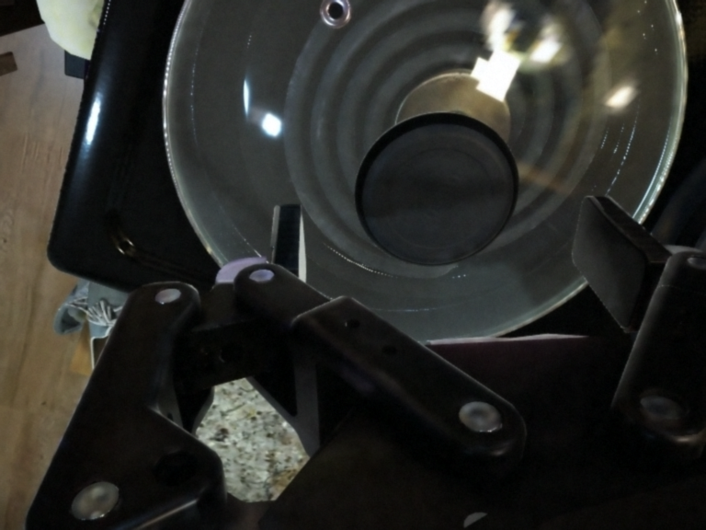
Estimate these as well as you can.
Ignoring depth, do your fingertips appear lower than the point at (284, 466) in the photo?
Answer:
no
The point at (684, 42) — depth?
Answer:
207mm
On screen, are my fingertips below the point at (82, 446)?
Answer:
no
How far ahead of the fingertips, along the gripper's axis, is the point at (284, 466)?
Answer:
152mm
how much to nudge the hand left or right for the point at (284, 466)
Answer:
left by 71mm
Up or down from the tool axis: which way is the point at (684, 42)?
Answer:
up
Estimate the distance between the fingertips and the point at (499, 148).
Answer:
30mm
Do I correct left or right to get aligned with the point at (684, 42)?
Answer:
right
